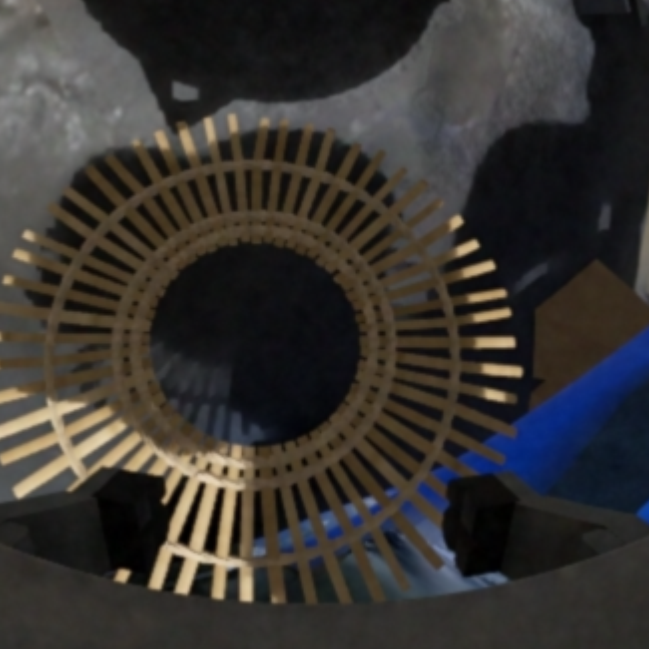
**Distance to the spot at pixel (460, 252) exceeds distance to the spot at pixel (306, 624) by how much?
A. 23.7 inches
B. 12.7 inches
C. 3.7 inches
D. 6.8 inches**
D

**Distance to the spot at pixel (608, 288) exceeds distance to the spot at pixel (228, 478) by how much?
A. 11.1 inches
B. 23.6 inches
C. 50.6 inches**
A

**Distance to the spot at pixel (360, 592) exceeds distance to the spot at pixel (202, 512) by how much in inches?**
1.0 inches.

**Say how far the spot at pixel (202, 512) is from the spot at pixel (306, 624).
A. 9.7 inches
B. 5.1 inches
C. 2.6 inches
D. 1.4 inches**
B

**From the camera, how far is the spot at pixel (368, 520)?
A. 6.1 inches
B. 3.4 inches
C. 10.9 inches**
A

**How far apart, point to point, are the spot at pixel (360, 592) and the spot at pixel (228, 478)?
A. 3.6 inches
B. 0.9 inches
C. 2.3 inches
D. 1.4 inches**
A

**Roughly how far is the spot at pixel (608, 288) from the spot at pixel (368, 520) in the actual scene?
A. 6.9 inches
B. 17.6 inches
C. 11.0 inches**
B

